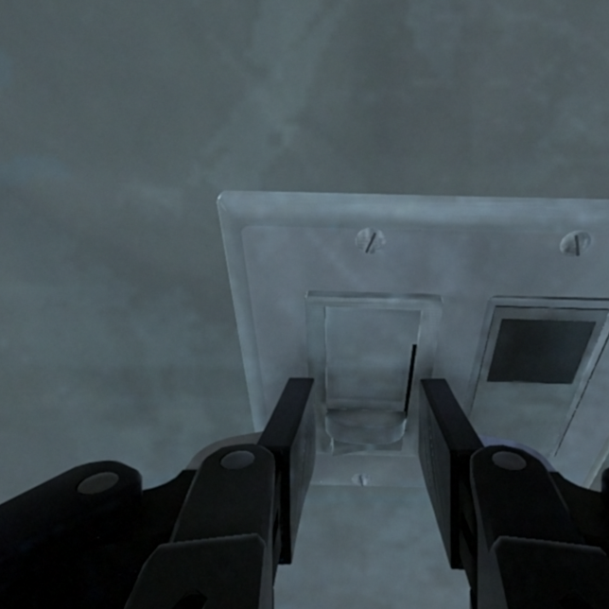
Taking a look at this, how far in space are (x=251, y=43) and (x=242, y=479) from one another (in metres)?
0.074

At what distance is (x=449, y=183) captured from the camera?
0.086 metres

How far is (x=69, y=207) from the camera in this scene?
0.102 m

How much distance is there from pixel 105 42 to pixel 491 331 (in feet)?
0.348

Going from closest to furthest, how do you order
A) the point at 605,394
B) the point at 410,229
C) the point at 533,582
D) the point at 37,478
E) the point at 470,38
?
the point at 533,582 < the point at 470,38 < the point at 410,229 < the point at 605,394 < the point at 37,478

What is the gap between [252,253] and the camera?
98mm

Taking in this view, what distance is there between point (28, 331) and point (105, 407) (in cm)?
3.4

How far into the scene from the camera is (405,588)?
22.1 cm

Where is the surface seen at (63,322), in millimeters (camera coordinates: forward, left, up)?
(127, 65, -3)

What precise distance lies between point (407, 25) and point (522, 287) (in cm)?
6.4

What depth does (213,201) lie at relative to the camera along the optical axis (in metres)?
0.096

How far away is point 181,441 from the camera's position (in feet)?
0.521

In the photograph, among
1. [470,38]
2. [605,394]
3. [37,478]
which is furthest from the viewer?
[37,478]

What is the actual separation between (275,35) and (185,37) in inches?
0.67

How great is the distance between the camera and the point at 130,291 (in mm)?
117

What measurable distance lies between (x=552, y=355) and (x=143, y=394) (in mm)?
122

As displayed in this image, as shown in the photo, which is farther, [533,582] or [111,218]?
[111,218]

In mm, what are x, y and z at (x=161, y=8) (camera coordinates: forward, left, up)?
(72, 26, 54)

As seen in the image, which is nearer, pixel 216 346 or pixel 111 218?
pixel 111 218

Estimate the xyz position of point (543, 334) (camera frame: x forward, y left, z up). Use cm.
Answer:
(10.3, -6.3, -0.7)

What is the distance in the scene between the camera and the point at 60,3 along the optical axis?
74mm

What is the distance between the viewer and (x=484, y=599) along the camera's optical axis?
0.181 ft
